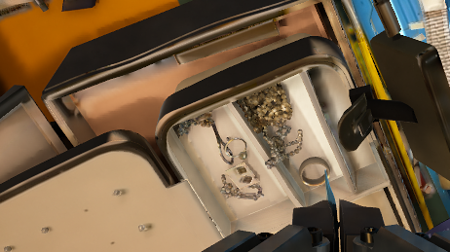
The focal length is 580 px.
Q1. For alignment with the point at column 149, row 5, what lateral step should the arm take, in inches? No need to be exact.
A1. 5in to the left, roughly.

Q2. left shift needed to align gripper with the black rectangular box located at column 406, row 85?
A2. No

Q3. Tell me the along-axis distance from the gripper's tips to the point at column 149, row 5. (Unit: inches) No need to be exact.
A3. About 6in, forward only.

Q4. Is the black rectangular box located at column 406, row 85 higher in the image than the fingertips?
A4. Yes.

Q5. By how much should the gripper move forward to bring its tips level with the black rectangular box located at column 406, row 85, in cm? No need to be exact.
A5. 3cm along the approach axis.

